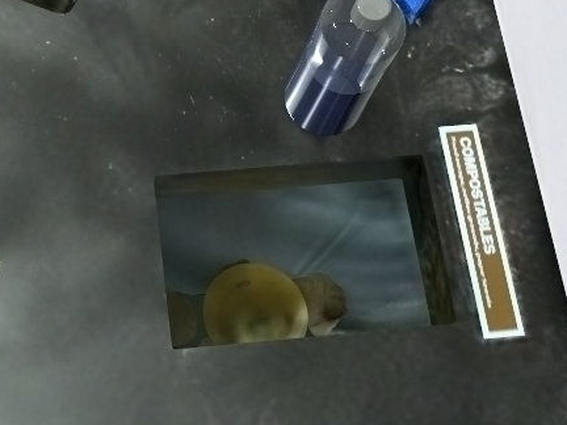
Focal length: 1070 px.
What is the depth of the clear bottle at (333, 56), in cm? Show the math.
Actual size ≈ 6.1 cm
Edge pixels: (307, 44), (380, 78)
Size in pixels = √((380 - 307)² + (78 - 44)²) = 81 px
Distance from the camera = focal length · actual size / size in pixels = 1070 · 6.1 / 81 = 80.6 cm
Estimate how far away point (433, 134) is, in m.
0.924
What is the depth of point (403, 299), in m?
1.232
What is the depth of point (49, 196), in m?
0.890
